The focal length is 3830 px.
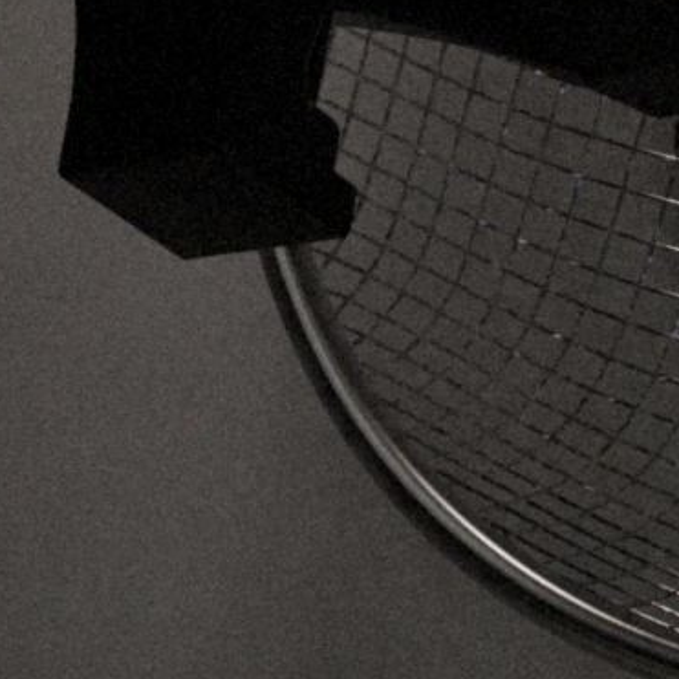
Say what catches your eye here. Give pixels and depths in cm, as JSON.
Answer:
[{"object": "silver wire mesh basket", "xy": [562, 601], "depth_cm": 46.4}]

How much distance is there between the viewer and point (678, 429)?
53.6 cm

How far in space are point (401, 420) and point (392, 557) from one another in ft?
0.066

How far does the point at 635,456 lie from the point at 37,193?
0.107 metres

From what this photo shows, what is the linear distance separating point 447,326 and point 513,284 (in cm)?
1.1

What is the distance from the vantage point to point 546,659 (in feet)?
1.758

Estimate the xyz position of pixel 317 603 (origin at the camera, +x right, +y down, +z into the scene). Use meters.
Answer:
(-0.003, 0.038, 0.551)

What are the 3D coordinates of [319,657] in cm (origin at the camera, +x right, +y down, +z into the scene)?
(-0.3, 4.6, 54.9)

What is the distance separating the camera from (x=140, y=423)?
56.8 centimetres

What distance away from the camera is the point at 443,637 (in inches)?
21.36

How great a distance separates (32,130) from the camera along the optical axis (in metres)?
0.587

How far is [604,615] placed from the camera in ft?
1.515

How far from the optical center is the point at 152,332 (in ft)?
1.874

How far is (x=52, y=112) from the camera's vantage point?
0.586 meters

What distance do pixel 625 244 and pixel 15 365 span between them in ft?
0.319
